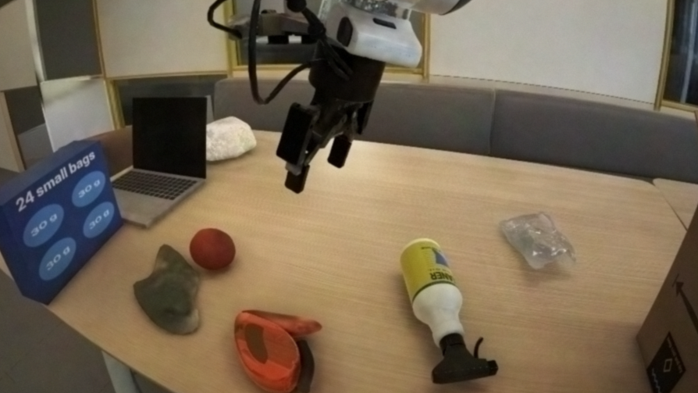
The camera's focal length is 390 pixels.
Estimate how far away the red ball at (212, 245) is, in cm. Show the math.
Actual size ≈ 7.0 cm
Endpoints: (212, 228), (212, 270)
Size in pixels = 270 − 228 = 42 px
Depth = focal length × actual size / size in pixels = 390 × 7.0 / 42 = 65.0 cm
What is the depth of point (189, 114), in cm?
92.3
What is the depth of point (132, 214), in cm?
78.0
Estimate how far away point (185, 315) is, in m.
0.526
